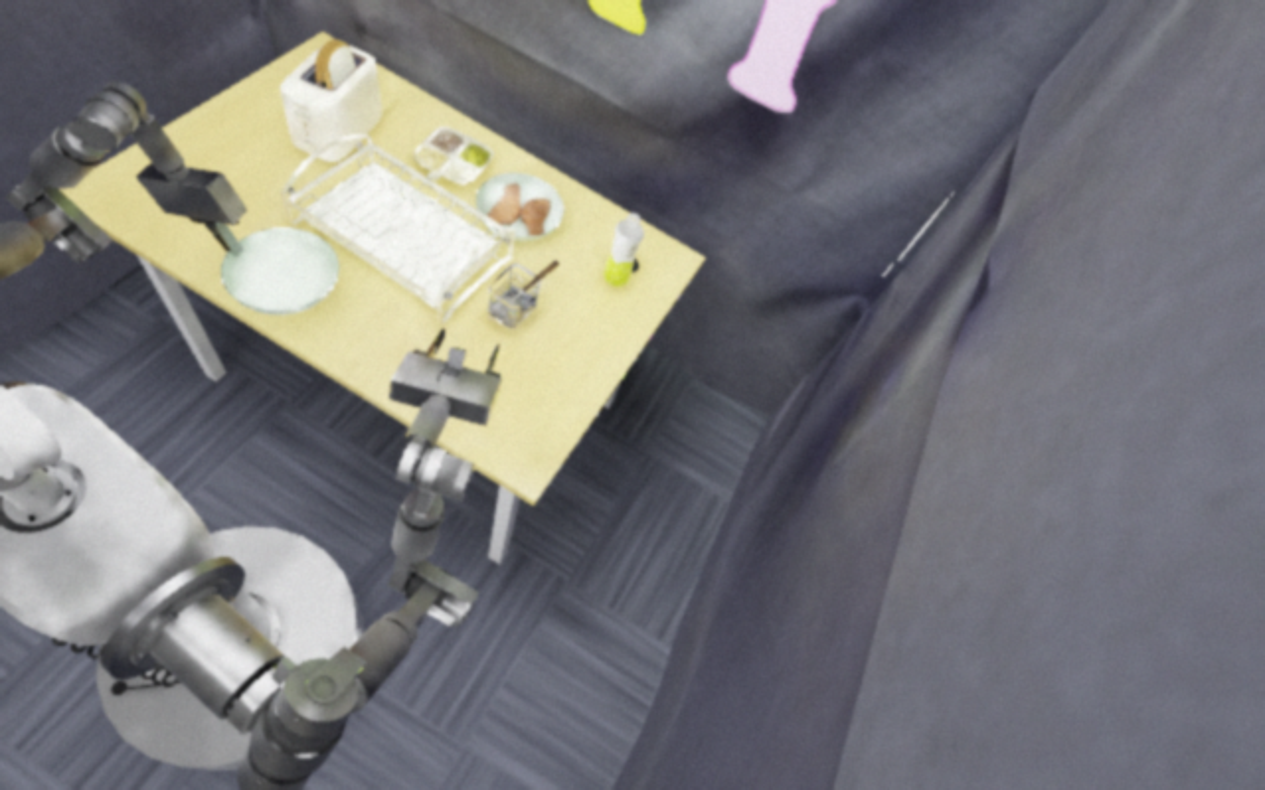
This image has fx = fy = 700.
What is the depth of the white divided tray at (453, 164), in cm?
172.9
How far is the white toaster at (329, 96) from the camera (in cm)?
160.9
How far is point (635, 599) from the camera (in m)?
2.058
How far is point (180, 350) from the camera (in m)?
2.122
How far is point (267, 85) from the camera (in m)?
1.727
